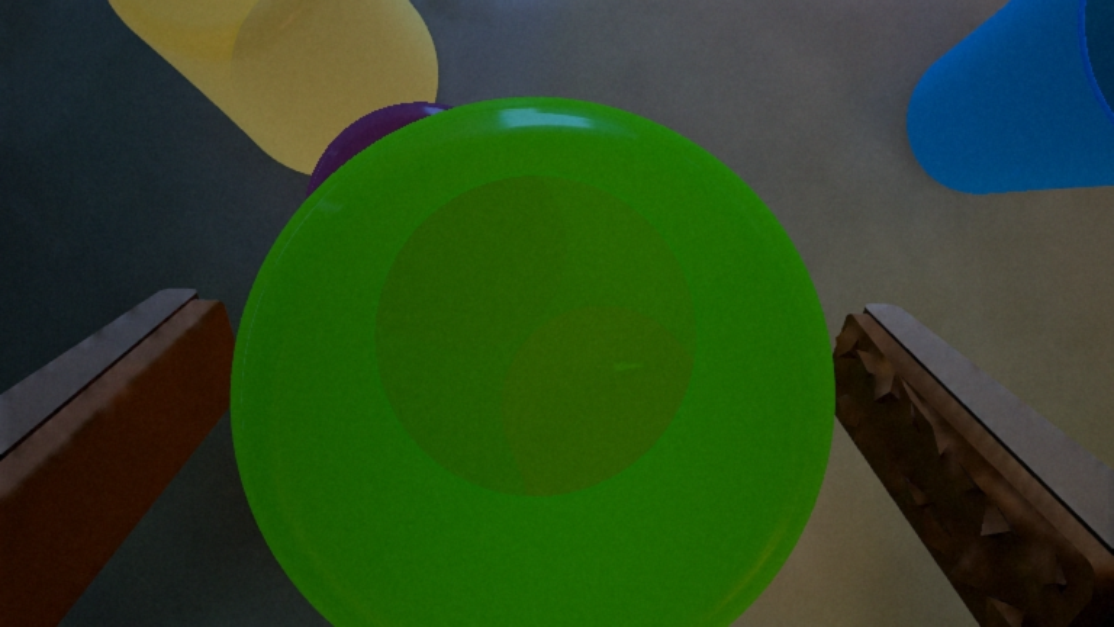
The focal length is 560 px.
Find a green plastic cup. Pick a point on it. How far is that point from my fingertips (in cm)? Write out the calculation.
Where the fingertips would meet: at (534, 348), depth ~ 6.8 cm
Green plastic cup: at (589, 363), depth ~ 4.9 cm
Ahead = object depth - fingertip depth = 4.9 - 6.8 = -1.9 cm
Right of the fingertips ~ 0.6 cm
Down from the fingertips ~ 0.0 cm
Total distance = sqrt(ahead**2 + right**2 + down**2) = sqrt((-1.9)**2 + 0.6**2 + 0.0**2) = 2.0 cm
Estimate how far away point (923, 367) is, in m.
0.056
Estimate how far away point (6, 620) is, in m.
0.039
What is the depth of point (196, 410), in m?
0.060
